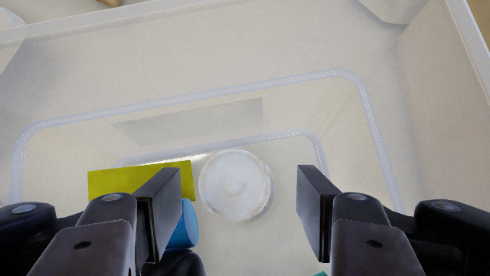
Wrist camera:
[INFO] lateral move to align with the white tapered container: 0.3 centimeters right
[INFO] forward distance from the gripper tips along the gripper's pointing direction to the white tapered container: 1.2 centimeters
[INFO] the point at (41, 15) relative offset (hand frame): 18.1 centimeters left, 11.7 centimeters up, 12.9 centimeters forward
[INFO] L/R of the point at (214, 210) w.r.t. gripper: left
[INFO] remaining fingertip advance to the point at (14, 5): 13.5 centimeters
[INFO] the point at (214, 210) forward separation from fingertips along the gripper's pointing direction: 1.1 centimeters
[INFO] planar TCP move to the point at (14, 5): 21.0 centimeters left, 12.8 centimeters up
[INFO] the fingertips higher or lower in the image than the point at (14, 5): lower
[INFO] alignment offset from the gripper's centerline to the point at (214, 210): 1.3 centimeters left, 1.5 centimeters down
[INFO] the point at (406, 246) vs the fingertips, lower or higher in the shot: lower
